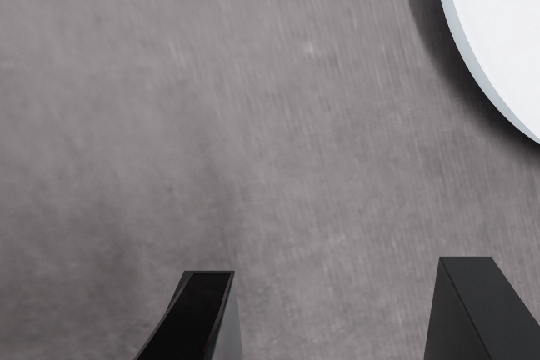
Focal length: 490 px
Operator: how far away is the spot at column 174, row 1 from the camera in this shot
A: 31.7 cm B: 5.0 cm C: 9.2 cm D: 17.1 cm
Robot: D: 17.1 cm
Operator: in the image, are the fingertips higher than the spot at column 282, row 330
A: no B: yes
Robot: B: yes
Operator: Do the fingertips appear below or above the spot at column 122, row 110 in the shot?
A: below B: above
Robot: A: below
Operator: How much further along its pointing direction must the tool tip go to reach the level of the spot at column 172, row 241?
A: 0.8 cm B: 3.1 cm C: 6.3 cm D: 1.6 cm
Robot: C: 6.3 cm
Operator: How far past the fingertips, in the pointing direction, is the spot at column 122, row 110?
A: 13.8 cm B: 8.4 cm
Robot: B: 8.4 cm
